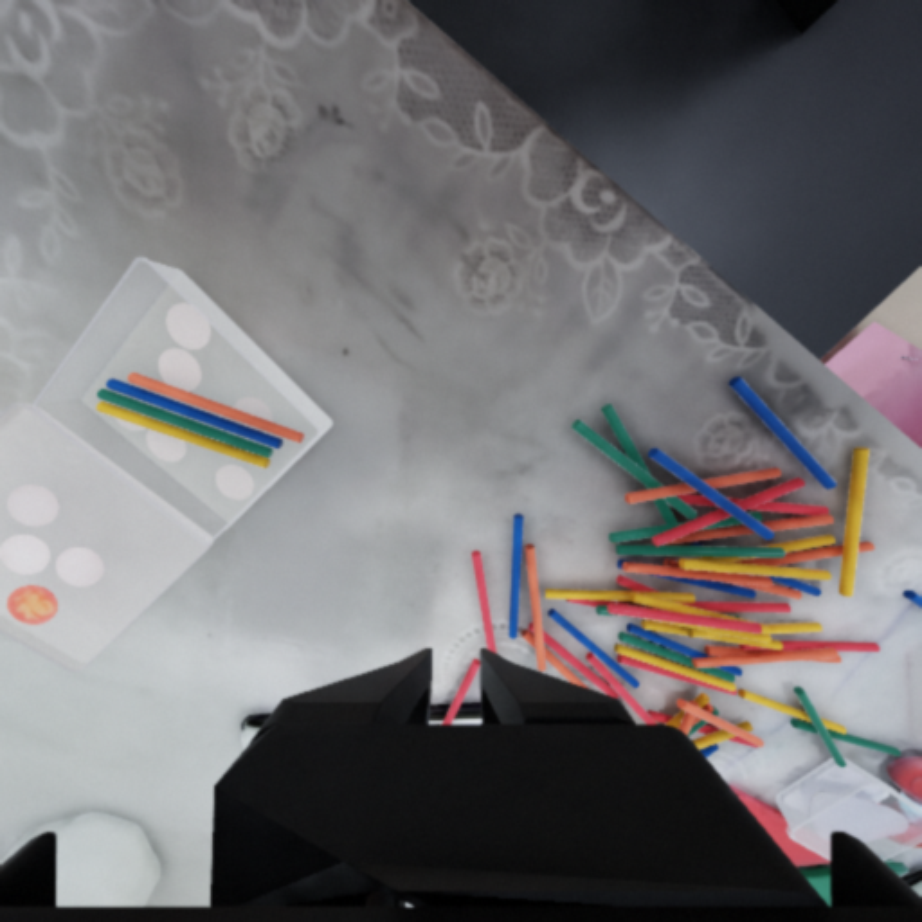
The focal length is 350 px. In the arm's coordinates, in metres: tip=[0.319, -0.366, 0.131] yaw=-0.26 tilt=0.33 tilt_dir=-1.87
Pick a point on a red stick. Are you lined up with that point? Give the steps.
Red stick: pixel (488, 634)
Going straight down, the gripper lands at: (458, 570)
Gap right in the image ~ 0.016 m
Gap up in the image ~ -0.038 m
Image right, in the arm's axes = (cos(yaw), sin(yaw)) = (cos(-0.26), sin(-0.26)) = (0.966, -0.257)
Image up, in the arm's axes = (-sin(yaw), cos(yaw)) = (0.257, 0.966)
Move = gap right * image right + gap up * image up = 0.016 * (0.966, -0.257) + (-0.038) * (0.257, 0.966) = (0.006, -0.041) m
Goal = tip + move = (0.319, -0.366) + (0.006, -0.041) = (0.325, -0.407) m
Distance to move = sqrt(0.006**2 + (-0.041)**2) = 0.041 m
Lined up (within 0.02 m)? 0.041 >= 0.02, so no
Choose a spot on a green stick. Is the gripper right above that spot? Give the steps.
Green stick: pixel (186, 422)
Going straight down, the gripper lands at: (458, 570)
Gap right in the image ~ -0.120 m
Gap up in the image ~ 0.081 m
Image right, in the arm's axes = (cos(yaw), sin(yaw)) = (cos(-0.26), sin(-0.26)) = (0.966, -0.257)
Image up, in the arm's axes = (-sin(yaw), cos(yaw)) = (0.257, 0.966)
Move = gap right * image right + gap up * image up = -0.120 * (0.966, -0.257) + 0.081 * (0.257, 0.966) = (-0.095, 0.109) m
Goal = tip + move = (0.319, -0.366) + (-0.095, 0.109) = (0.224, -0.257) m
Distance to move = sqrt((-0.095)**2 + 0.109**2) = 0.145 m
Lined up (within 0.02 m)? 0.145 >= 0.02, so no
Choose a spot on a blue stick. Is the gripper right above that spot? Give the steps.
Blue stick: pixel (515, 587)
Going straight down, the gripper lands at: (458, 570)
Gap right in the image ~ 0.030 m
Gap up in the image ~ -0.008 m
Image right, in the arm's axes = (cos(yaw), sin(yaw)) = (cos(-0.26), sin(-0.26)) = (0.966, -0.257)
Image up, in the arm's axes = (-sin(yaw), cos(yaw)) = (0.257, 0.966)
Move = gap right * image right + gap up * image up = 0.030 * (0.966, -0.257) + (-0.008) * (0.257, 0.966) = (0.027, -0.015) m
Goal = tip + move = (0.319, -0.366) + (0.027, -0.015) = (0.346, -0.381) m
Distance to move = sqrt(0.027**2 + (-0.015)**2) = 0.031 m
Lined up (within 0.02 m)? 0.031 >= 0.02, so no
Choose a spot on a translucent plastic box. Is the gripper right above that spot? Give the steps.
Translucent plastic box: pixel (72, 591)
Going straight down, the gripper lands at: (458, 570)
Gap right in the image ~ -0.182 m
Gap up in the image ~ 0.003 m
Image right, in the arm's axes = (cos(yaw), sin(yaw)) = (cos(-0.26), sin(-0.26)) = (0.966, -0.257)
Image up, in the arm's axes = (-sin(yaw), cos(yaw)) = (0.257, 0.966)
Move = gap right * image right + gap up * image up = -0.182 * (0.966, -0.257) + 0.003 * (0.257, 0.966) = (-0.175, 0.050) m
Goal = tip + move = (0.319, -0.366) + (-0.175, 0.050) = (0.144, -0.316) m
Distance to move = sqrt((-0.175)**2 + 0.050**2) = 0.182 m
Lined up (within 0.02 m)? 0.182 >= 0.02, so no
